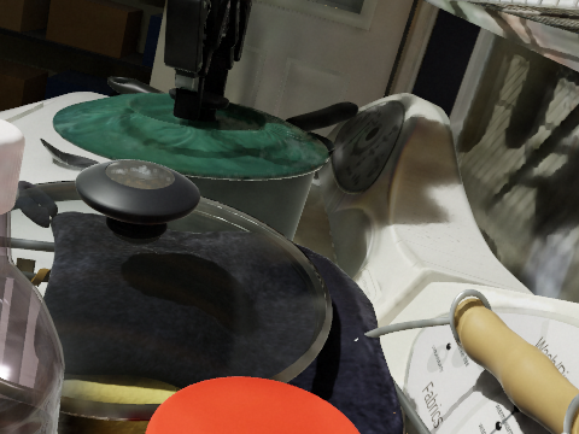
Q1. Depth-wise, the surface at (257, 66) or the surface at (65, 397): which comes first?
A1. surface at (65, 397)

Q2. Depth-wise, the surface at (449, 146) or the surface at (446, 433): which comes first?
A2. surface at (446, 433)

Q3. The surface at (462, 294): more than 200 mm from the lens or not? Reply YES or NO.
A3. YES

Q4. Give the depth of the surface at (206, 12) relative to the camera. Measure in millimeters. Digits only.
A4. 495

